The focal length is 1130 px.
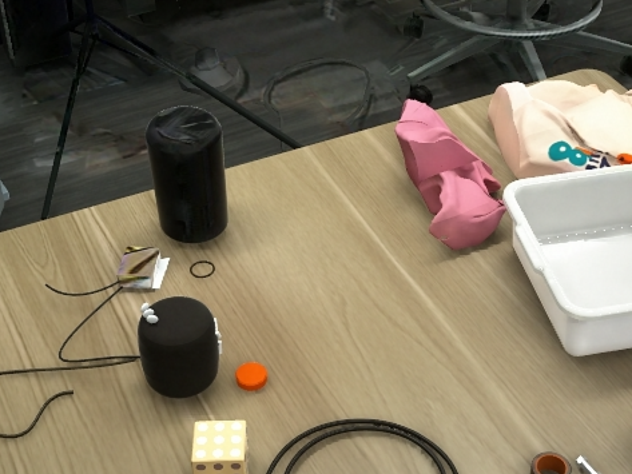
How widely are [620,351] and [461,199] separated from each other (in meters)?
0.29

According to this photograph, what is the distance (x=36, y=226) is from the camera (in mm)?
1602

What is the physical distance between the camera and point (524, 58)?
3032mm

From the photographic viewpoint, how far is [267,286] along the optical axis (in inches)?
58.95

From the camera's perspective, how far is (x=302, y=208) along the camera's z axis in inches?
63.83

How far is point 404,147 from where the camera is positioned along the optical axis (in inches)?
63.12

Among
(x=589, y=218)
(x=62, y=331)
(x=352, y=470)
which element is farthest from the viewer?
(x=589, y=218)

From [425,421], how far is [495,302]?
225 millimetres

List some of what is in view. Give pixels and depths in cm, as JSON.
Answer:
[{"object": "small black round speaker", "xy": [171, 335], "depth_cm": 128.7}, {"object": "black cylindrical speaker", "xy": [201, 190], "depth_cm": 150.0}, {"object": "pink cloth", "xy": [440, 172], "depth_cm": 161.0}, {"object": "swivel chair", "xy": [495, 30], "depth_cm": 292.8}, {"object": "white plastic bin", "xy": [624, 234], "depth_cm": 156.1}]

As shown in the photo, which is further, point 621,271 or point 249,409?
point 621,271

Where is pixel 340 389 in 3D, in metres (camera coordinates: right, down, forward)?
(0.029, 0.183, 1.356)

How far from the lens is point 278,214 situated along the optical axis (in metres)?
1.61

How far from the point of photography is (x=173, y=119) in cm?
149.3

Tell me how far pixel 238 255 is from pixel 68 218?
0.26m

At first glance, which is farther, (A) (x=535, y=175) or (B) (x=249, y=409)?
(A) (x=535, y=175)

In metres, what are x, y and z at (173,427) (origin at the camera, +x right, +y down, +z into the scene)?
(-0.166, 0.222, 1.315)

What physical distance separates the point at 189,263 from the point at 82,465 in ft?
1.16

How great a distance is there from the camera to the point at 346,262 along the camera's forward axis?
1531mm
